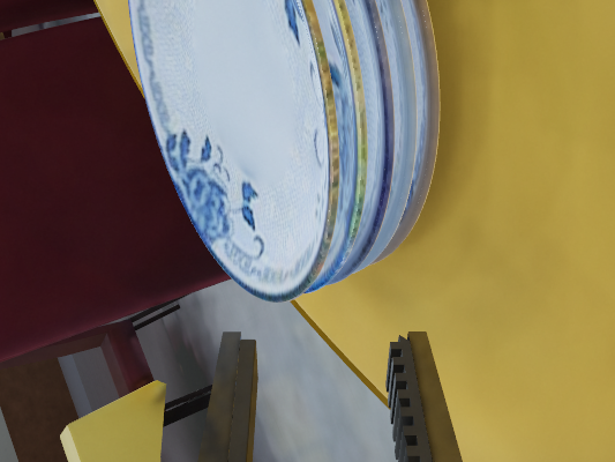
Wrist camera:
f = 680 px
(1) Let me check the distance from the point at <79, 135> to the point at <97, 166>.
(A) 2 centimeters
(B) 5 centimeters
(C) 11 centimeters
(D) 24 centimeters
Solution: (B) 5 centimeters
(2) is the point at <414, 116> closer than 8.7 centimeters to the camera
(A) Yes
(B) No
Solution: (B) No
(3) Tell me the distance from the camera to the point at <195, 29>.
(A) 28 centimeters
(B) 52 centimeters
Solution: (A) 28 centimeters
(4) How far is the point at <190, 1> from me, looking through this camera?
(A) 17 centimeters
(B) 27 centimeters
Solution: (B) 27 centimeters
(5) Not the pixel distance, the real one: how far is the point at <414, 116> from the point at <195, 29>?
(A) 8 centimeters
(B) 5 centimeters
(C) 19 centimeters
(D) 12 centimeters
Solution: (D) 12 centimeters
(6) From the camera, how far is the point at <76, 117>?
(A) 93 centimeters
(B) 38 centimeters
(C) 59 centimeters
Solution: (A) 93 centimeters
